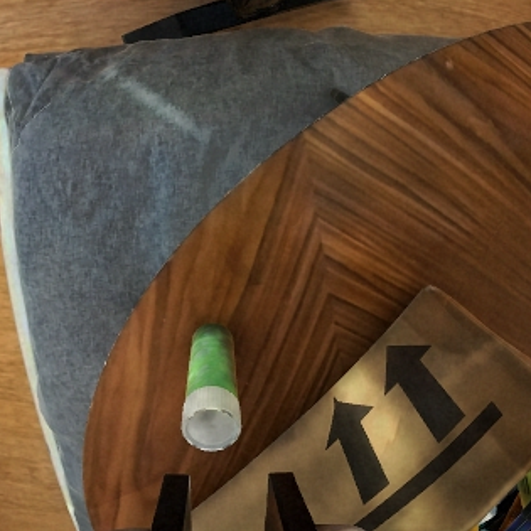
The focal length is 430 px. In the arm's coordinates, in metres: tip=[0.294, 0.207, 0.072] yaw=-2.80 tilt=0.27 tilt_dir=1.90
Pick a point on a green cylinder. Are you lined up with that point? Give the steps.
Green cylinder: pixel (208, 361)
Spot straight below the gripper: (222, 362)
Offset right in the image ≈ -0.005 m
Offset up in the image ≈ 0.021 m
Image right, in the arm's axes = (cos(yaw), sin(yaw)) = (cos(-2.80), sin(-2.80)) = (-0.942, -0.335)
Image up, in the arm's axes = (-sin(yaw), cos(yaw)) = (0.335, -0.942)
Move = offset right × image right + offset up × image up = -0.005 × (-0.942, -0.335) + 0.021 × (0.335, -0.942) = (0.012, -0.018) m
New position = tip + move = (0.294, 0.207) + (0.012, -0.018) = (0.306, 0.189) m
Length of the move = √(0.012² + (-0.018)²) = 0.022 m
Lined up (within 0.02 m)? 0.022 ≥ 0.02, so no
